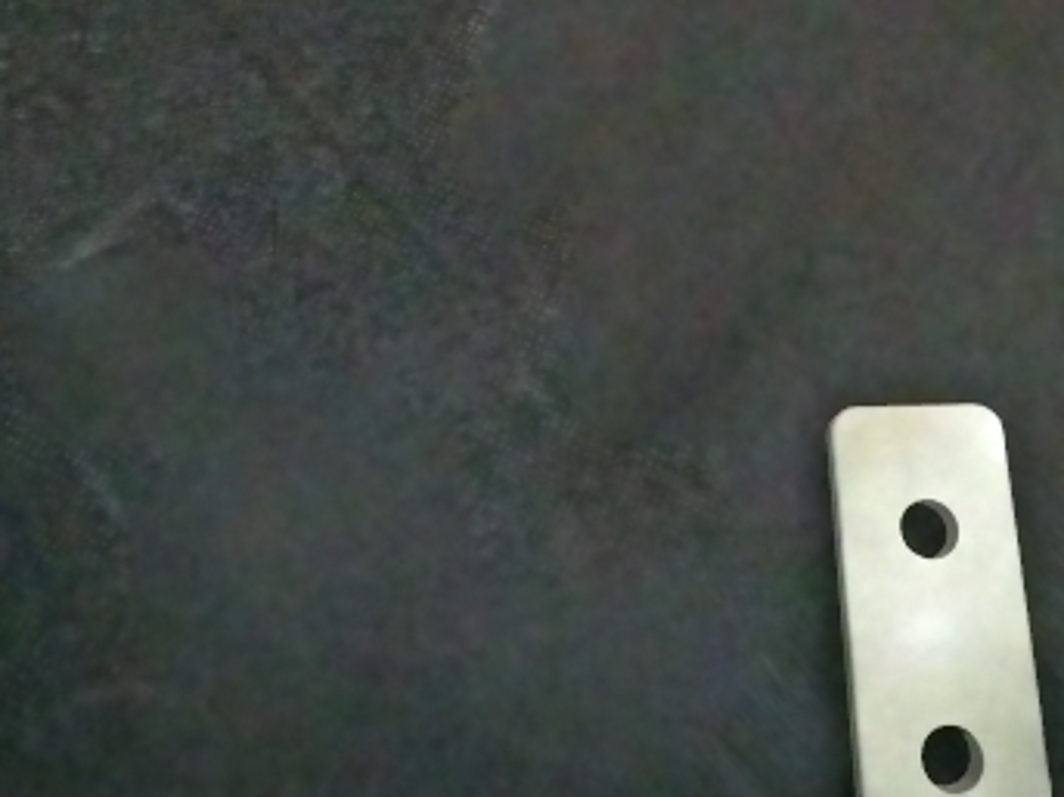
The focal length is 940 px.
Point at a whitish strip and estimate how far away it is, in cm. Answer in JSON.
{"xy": [960, 665], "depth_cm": 15.3}
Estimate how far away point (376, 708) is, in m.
0.158
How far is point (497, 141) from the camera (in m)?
0.191
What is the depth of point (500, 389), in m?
0.175
